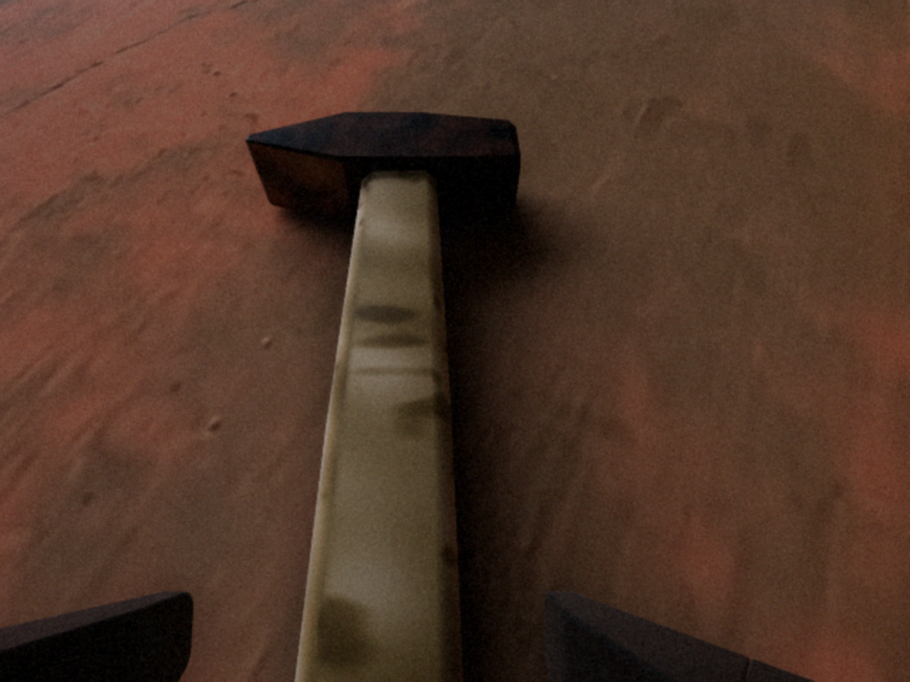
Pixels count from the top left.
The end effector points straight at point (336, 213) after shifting 0.021 meters to the left and 0.087 meters up.
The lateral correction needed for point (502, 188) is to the right.
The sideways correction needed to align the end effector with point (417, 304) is 0.005 meters to the right.
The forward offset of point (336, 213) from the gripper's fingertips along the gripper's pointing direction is 0.057 meters.
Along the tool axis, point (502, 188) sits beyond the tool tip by 0.050 meters.
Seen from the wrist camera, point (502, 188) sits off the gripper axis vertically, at 0.092 meters up.
